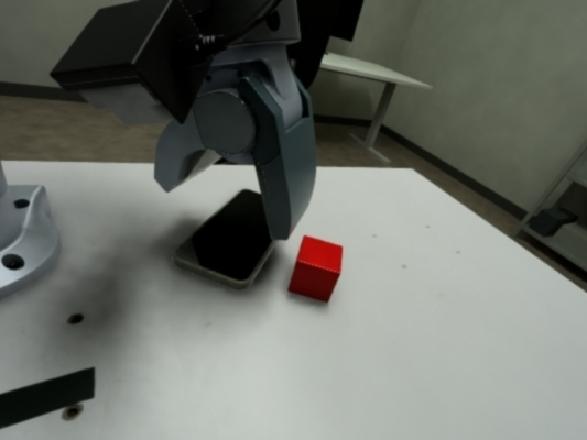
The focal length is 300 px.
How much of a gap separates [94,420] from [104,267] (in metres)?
0.121

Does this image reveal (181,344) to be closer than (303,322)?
Yes

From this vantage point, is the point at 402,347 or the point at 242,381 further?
the point at 402,347

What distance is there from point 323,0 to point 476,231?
1510 mm

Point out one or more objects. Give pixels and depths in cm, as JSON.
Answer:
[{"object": "red cube", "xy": [322, 268], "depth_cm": 25.7}]

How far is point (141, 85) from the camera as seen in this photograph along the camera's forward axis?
4.85 inches

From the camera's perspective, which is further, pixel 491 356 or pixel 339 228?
pixel 339 228

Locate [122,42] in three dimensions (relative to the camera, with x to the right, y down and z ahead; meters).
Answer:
(-0.066, -0.069, 0.121)

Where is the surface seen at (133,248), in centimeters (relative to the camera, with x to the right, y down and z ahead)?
(-14.5, 2.6, 28.7)

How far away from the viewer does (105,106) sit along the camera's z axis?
14.1 cm

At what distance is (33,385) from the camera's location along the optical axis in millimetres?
185

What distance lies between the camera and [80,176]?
35.8cm

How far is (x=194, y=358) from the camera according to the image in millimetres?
215

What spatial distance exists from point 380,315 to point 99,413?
219mm

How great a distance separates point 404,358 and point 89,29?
29.2 centimetres

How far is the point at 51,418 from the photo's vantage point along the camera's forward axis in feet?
0.569

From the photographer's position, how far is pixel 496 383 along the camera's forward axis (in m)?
0.244

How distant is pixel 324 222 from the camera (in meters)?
0.389
